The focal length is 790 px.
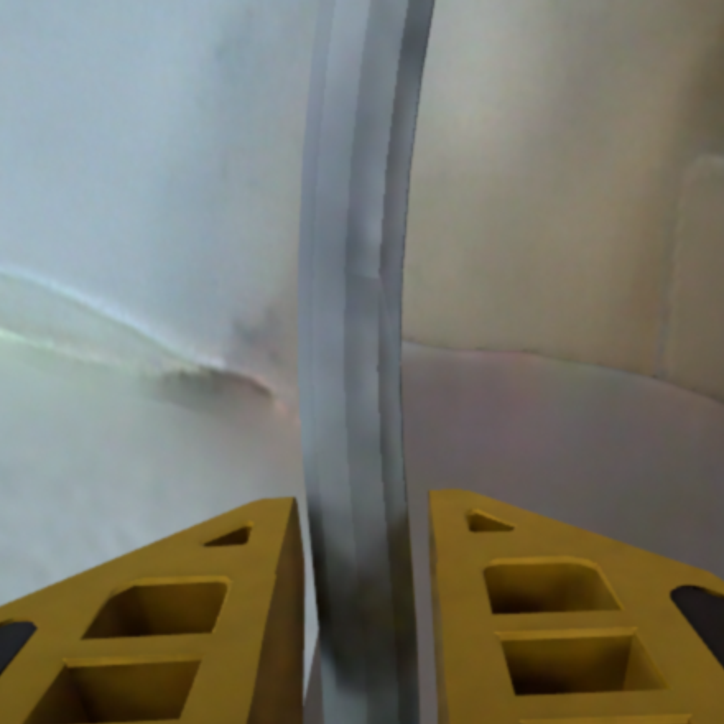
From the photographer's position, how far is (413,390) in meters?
0.164

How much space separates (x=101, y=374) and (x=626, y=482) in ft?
0.393

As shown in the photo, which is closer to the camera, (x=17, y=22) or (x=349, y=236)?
(x=349, y=236)

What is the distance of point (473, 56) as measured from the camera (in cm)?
14.9

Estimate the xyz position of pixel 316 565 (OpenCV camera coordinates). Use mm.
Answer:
(-5, 24, 95)

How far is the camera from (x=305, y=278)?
0.089 meters

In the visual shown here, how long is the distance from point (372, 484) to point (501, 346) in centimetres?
7.5

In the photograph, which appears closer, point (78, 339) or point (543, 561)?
point (543, 561)

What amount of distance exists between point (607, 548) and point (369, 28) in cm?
5.7

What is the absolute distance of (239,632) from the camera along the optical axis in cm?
6.6

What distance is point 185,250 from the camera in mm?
176

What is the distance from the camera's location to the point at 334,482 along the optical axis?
90 millimetres

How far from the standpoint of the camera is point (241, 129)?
16.7 centimetres

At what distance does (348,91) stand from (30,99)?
0.419 feet

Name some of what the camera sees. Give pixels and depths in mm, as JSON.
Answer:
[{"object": "light grey cord", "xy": [334, 310], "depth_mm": 87}]

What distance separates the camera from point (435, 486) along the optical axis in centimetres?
16.7

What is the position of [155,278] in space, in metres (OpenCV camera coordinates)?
(-0.046, -0.019, 0.180)
